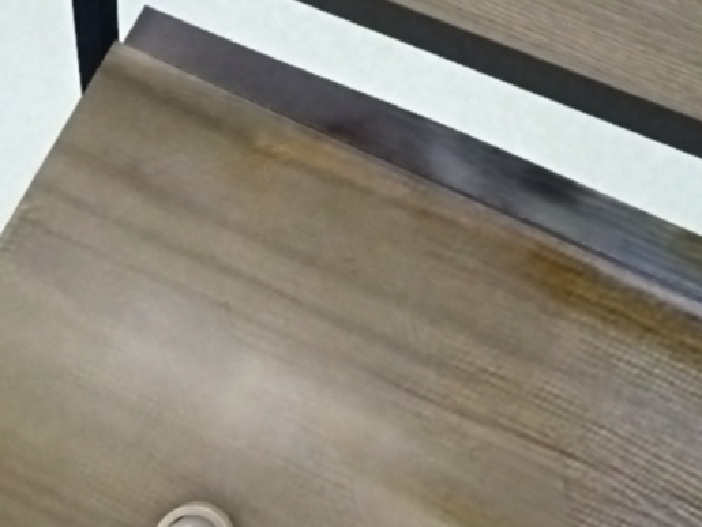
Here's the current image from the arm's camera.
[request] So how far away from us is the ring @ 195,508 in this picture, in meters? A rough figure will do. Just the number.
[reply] 0.23
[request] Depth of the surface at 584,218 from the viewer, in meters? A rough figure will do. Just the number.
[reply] 0.31
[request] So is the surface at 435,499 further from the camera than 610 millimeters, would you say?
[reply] No.
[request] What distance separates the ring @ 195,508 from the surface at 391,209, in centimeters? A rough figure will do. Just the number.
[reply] 20
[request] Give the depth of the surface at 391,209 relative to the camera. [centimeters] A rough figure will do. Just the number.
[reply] 31
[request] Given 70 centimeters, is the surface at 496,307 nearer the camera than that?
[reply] Yes.
